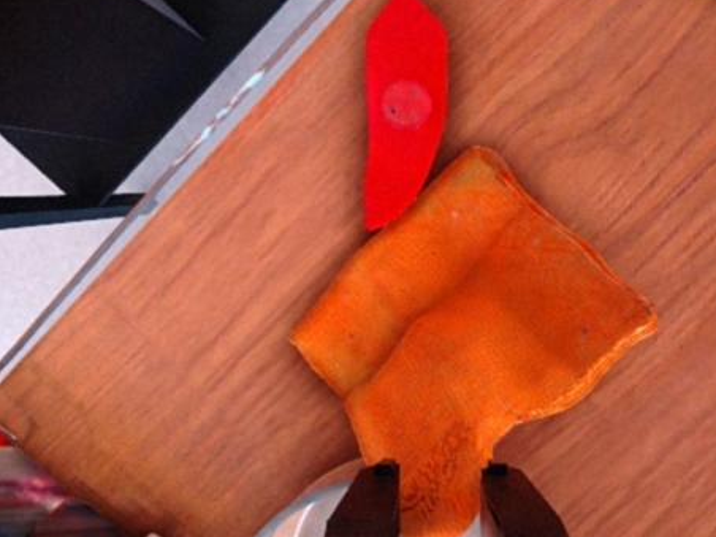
Q1. whats closer to the camera the spot at pixel (213, 102) or the spot at pixel (420, 365)
[a] the spot at pixel (213, 102)
[b] the spot at pixel (420, 365)
A1. b

Q2. Quick one: the spot at pixel (597, 331) or the flat red pointed slab at (415, 124), which is farther out from the camera?
[a] the spot at pixel (597, 331)
[b] the flat red pointed slab at (415, 124)
A2. b

Q3. Work out how far the flat red pointed slab at (415, 124) is from the spot at pixel (712, 192).
[a] 12.0 cm
[b] 6.5 cm
A3. a

Q4. The orange cloth at (487, 339) or the spot at pixel (21, 216), which one's closer?
[a] the spot at pixel (21, 216)
[b] the orange cloth at (487, 339)
A4. b

Q5. Relative to the camera, is the spot at pixel (182, 75) farther off than the spot at pixel (712, 192)?
[a] Yes
[b] No
A5. a

